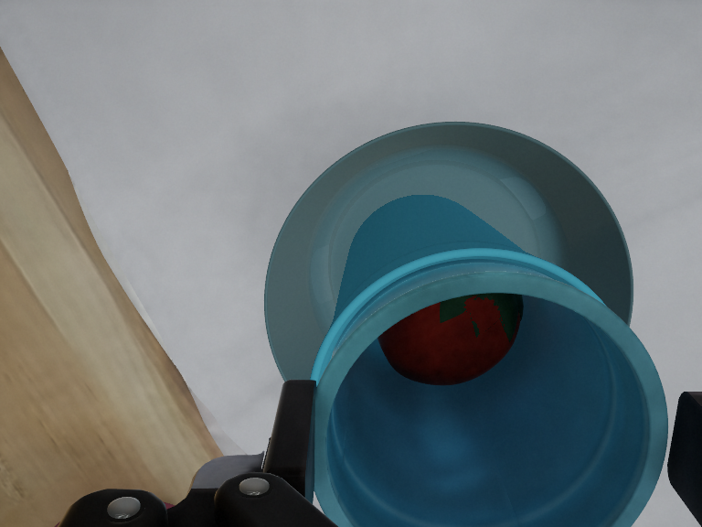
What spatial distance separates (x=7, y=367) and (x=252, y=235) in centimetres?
11.7

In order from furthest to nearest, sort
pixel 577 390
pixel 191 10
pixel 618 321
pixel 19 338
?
pixel 19 338 > pixel 191 10 > pixel 577 390 > pixel 618 321

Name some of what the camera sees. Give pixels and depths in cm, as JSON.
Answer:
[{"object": "blue cup", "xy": [401, 230], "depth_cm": 20.9}]

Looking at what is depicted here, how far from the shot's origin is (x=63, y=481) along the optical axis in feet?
1.037

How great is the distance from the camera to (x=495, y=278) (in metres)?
0.142

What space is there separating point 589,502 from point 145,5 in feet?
0.700

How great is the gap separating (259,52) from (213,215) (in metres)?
0.063

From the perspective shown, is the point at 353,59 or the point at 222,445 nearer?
the point at 353,59

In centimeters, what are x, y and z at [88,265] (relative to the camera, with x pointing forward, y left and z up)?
(28.8, 10.3, -0.1)

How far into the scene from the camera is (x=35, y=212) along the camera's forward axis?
0.282 m

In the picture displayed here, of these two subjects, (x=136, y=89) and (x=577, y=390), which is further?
(x=136, y=89)

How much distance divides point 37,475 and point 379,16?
0.775ft

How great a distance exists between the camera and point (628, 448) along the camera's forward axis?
0.530 ft

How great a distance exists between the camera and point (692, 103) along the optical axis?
26.7 centimetres

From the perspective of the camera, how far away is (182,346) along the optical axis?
295mm

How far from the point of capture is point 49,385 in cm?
30.3

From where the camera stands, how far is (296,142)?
0.272 metres

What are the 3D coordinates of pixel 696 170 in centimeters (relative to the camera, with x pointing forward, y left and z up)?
(27.5, -12.9, 3.5)
